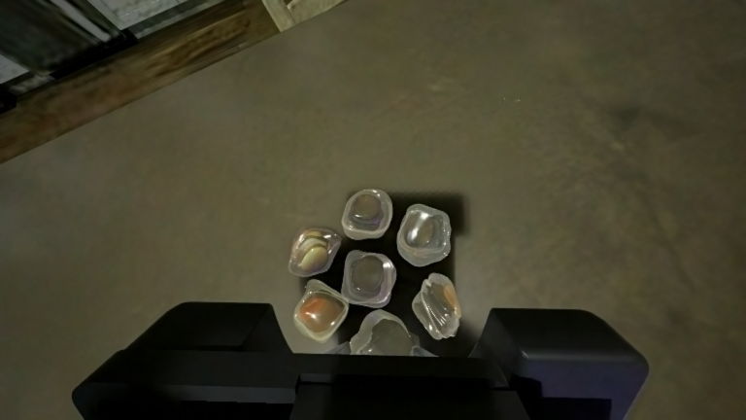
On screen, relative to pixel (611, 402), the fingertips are higher.
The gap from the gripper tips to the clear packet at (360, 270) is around 0.054 metres.
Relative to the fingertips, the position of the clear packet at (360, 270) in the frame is higher.
